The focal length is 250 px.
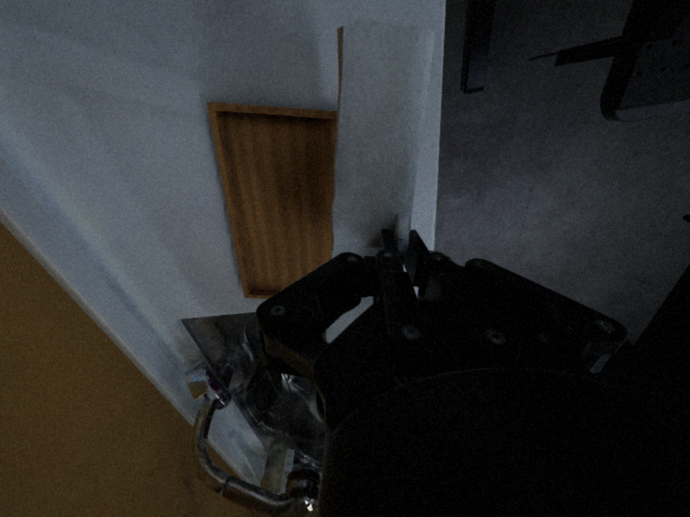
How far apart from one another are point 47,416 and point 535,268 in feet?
6.206

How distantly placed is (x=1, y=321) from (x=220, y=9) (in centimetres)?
49.9

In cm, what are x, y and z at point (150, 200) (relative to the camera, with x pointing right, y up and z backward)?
(-29.9, 8.9, -38.6)

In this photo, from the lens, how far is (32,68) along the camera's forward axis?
30.2cm

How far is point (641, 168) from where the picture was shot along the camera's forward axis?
45.16 inches

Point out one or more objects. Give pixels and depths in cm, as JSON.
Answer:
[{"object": "white serviette", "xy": [396, 62], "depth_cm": 11.9}, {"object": "wooden tray wall", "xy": [292, 110], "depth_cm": 29.7}, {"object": "faucet", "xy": [216, 395], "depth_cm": 55.9}]

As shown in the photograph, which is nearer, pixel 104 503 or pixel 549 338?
pixel 549 338

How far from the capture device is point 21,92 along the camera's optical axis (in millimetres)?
315

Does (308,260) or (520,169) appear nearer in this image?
(308,260)

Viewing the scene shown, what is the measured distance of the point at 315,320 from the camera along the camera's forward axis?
0.084 meters

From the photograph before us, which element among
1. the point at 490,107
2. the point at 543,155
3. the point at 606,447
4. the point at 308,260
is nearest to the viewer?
the point at 606,447

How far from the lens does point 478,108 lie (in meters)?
1.039

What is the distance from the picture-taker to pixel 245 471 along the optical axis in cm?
85.4

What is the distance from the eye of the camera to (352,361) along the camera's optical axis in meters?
0.074

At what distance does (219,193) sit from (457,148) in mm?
1089

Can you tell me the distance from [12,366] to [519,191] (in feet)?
5.387

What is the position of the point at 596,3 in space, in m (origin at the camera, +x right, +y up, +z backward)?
(0.868, 0.884, -0.868)

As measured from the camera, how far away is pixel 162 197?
384 millimetres
